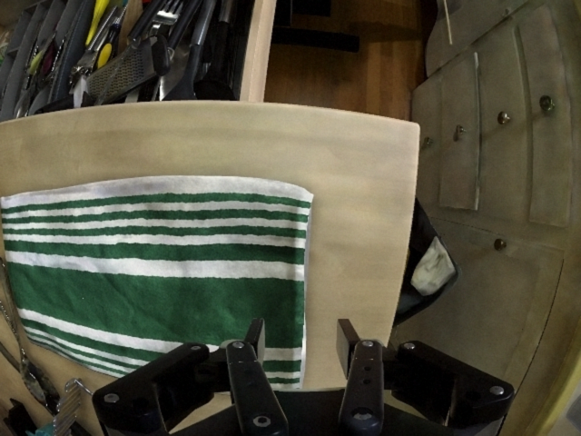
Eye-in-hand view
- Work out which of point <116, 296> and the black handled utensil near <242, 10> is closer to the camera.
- point <116, 296>
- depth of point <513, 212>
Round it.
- 47 centimeters
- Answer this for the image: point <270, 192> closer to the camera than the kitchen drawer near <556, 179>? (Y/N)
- Y
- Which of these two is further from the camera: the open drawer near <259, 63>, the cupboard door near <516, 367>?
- the cupboard door
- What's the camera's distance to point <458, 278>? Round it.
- 55 centimeters
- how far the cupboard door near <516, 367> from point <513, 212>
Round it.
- 33 centimeters
